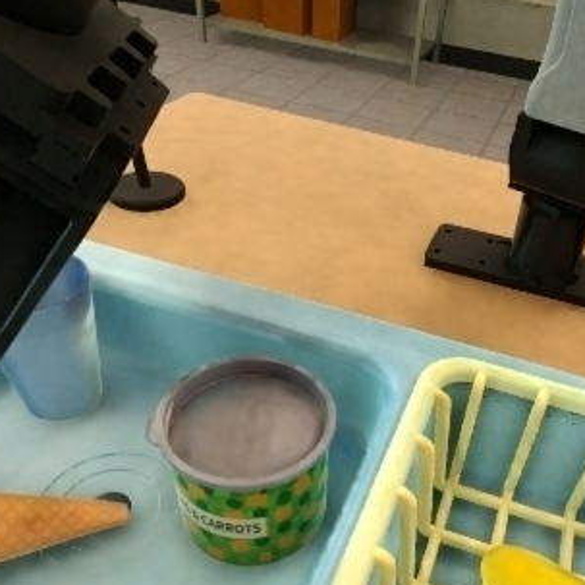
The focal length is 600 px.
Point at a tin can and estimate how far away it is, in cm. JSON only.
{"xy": [284, 520], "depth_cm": 22.8}
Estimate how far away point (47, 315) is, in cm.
24.4
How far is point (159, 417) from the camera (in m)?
0.220
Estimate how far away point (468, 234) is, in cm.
56.1
